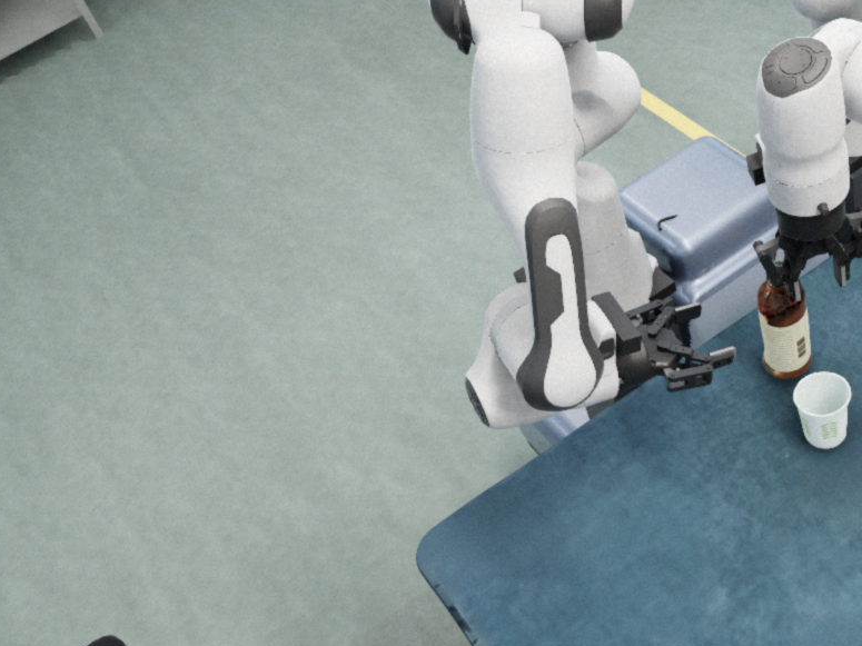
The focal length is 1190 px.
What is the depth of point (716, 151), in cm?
195.5
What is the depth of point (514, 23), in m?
1.221
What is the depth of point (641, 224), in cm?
189.6
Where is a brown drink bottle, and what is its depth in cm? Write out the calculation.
Location: (783, 318)
Endpoints: (761, 331), (808, 327)
Apparent span = √((808 - 761)² + (331 - 327)²) = 47 px
Real span ≈ 6.1 cm
Depth = focal length × real span / apparent span = 1190 × 6.1 / 47 = 154.4 cm
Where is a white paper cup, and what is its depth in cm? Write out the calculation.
Location: (830, 409)
Endpoints: (821, 371), (821, 448)
Apparent span = 448 - 371 = 77 px
Real span ≈ 10.2 cm
Depth = focal length × real span / apparent span = 1190 × 10.2 / 77 = 157.6 cm
